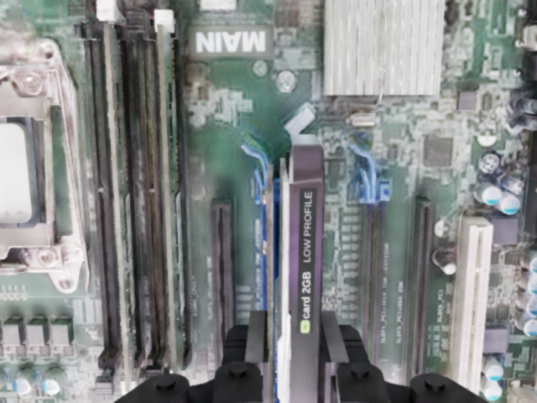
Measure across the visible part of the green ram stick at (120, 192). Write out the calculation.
Real span ~ 13.2 cm
Endpoints: (110, 26), (132, 376)
Apparent span = sqrt((132 - 110)**2 + (376 - 26)**2) = 351 px
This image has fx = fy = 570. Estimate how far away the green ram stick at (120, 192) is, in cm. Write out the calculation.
Depth = focal length * real span / apparent span = 570 * 13.2 / 351 = 21.4 cm
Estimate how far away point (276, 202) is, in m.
0.223
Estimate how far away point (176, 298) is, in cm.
21.6
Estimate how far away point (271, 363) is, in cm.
16.4
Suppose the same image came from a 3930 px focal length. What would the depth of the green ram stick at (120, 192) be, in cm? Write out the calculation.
Depth = focal length * real span / apparent span = 3930 * 13.2 / 351 = 147.8 cm
